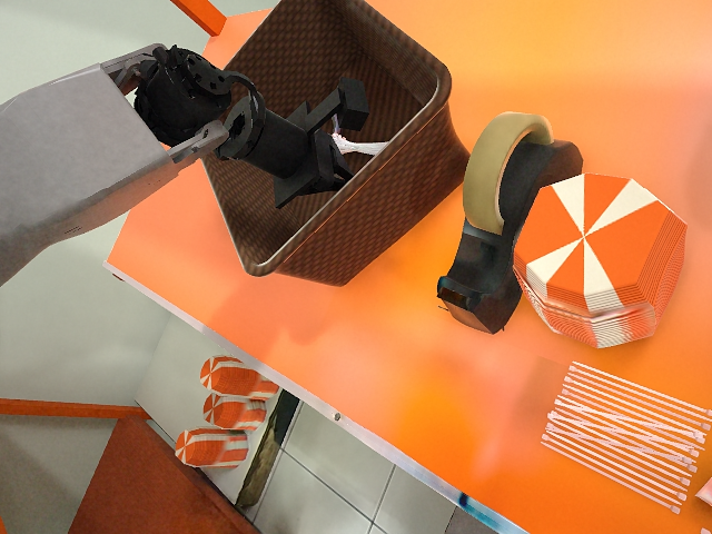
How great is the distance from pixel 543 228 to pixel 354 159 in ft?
1.047

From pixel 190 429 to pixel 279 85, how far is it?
1.121m

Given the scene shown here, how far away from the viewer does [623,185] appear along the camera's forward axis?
312 mm

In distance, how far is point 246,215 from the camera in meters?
0.519

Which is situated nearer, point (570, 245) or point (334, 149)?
point (570, 245)

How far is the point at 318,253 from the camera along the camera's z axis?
459mm

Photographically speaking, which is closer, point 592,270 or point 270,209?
point 592,270

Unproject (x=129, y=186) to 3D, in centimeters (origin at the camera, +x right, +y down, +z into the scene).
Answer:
(-17.8, -6.3, 34.7)

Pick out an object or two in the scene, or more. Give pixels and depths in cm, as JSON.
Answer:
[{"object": "white zip tie", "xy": [682, 496], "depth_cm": 31.0}]

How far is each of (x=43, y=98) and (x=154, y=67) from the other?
0.091m

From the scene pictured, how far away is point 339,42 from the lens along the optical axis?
63.3 centimetres

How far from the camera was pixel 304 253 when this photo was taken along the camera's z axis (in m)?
0.447

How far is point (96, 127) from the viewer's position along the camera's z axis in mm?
331

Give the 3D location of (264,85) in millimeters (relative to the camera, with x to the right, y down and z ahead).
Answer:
(-132, -262, 634)

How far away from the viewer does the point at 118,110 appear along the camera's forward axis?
0.339 meters

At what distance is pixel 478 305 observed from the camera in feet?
1.237

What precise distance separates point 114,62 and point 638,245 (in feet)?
1.359

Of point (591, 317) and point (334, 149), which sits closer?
point (591, 317)
